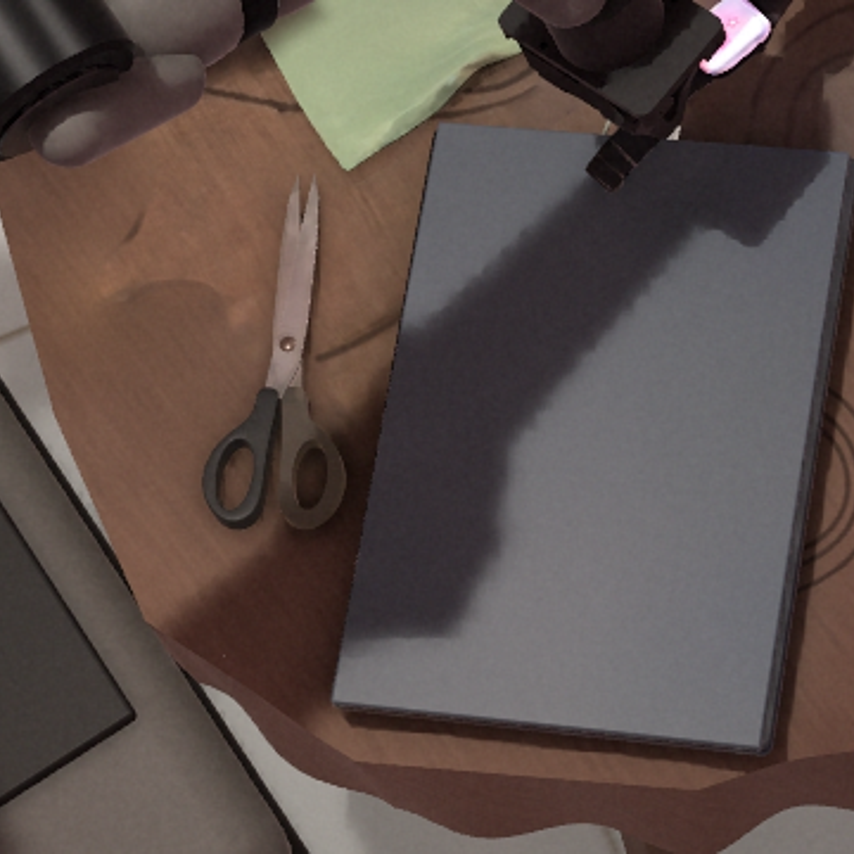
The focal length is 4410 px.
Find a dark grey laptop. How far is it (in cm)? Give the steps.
Location: (641, 345)
Edges: (387, 399), (815, 465)
Span in the image = sqrt((815 - 387)^2 + (465 - 399)^2) = 433 px
True span: about 22.9 cm
Distance from the camera = focal length * true span / span in the image = 4410 * 22.9 / 433 = 233.2 cm
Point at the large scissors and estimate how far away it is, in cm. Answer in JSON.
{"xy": [269, 402], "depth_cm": 232.3}
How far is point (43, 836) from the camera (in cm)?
275.8
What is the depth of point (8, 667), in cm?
279.1
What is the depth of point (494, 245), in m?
2.317
